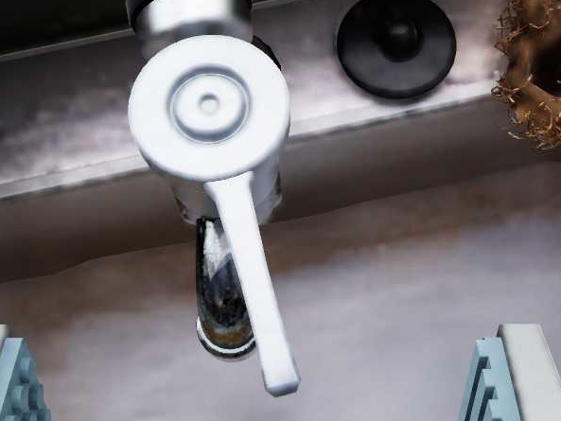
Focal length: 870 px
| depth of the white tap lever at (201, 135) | 6 in |
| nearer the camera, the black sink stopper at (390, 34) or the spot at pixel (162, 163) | The spot at pixel (162, 163) |
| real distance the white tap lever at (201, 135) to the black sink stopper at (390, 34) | 8 in |
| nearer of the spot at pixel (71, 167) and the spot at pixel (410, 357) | The spot at pixel (71, 167) |
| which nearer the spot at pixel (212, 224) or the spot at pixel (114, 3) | The spot at pixel (212, 224) |
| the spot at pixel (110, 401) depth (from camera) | 16 in |
